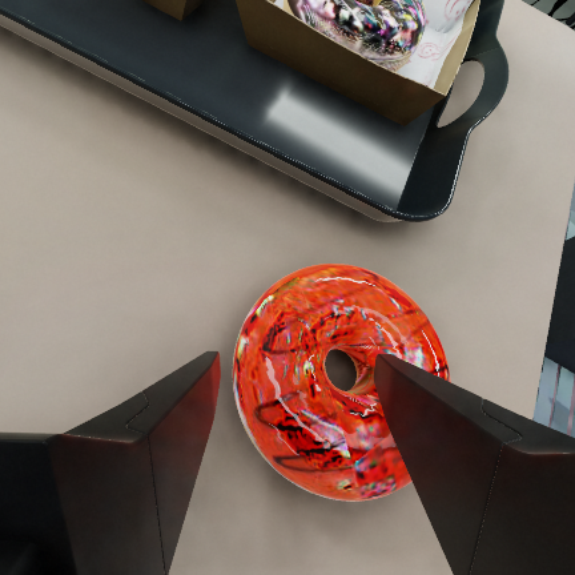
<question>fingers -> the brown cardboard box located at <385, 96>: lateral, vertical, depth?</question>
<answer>right by 6.2 cm, up by 11.3 cm, forward by 13.9 cm</answer>
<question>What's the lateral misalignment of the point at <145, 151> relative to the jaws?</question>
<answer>left by 7.9 cm</answer>
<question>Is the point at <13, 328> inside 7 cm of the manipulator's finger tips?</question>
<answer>no</answer>
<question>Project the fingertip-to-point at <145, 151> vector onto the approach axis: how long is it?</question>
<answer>approximately 9.6 cm</answer>
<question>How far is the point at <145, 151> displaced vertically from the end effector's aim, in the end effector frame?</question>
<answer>up by 7.7 cm</answer>
